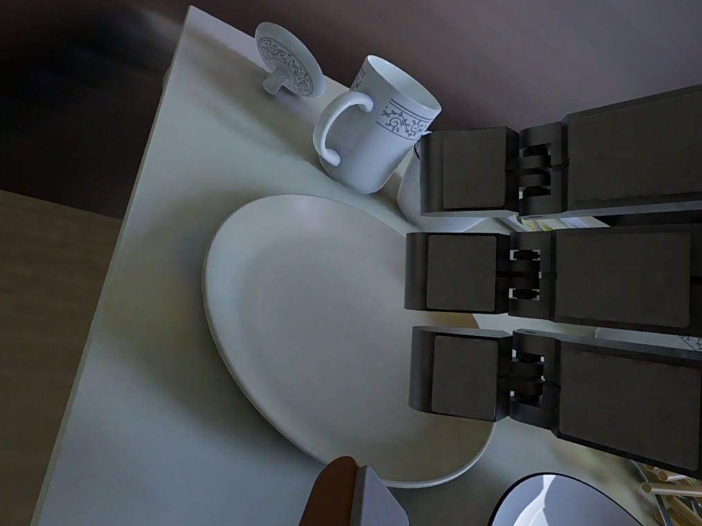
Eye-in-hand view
Measured from the camera, the white mug lid at x=297, y=66 is 40.3 cm away.
The depth of pixel x=417, y=162 is 36.8 cm.
The distance between the lens and the wooden chopstick at x=680, y=490 is 28.1 cm.
Out of pixel x=350, y=501 and pixel x=241, y=463, the one further from the camera is pixel x=241, y=463.
Looking through the camera, pixel x=550, y=488 is about 20.9 cm away.
Along the camera's viewing axis, pixel x=414, y=171 is 37.6 cm out.
Of pixel x=202, y=372 and pixel x=187, y=45, the one sitting further away is pixel x=187, y=45.
